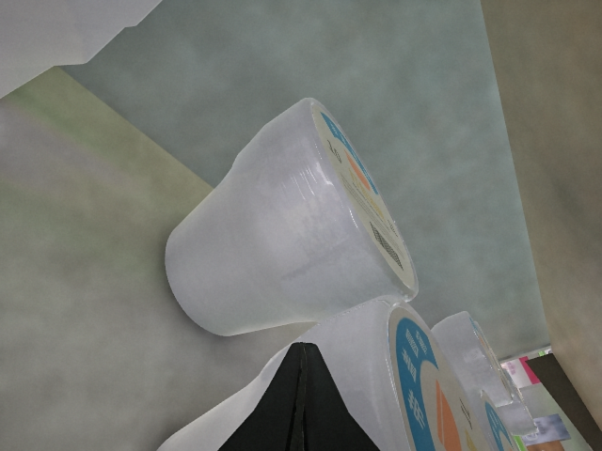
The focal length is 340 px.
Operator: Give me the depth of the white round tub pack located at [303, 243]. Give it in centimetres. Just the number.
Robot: 16.5
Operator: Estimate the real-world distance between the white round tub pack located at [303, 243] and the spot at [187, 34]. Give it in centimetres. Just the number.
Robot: 18.4
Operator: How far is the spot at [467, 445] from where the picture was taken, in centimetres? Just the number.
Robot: 13.6
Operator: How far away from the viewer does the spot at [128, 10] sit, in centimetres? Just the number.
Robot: 14.3
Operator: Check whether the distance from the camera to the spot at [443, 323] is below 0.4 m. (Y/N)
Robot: N
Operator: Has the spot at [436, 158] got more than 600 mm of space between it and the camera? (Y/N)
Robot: N
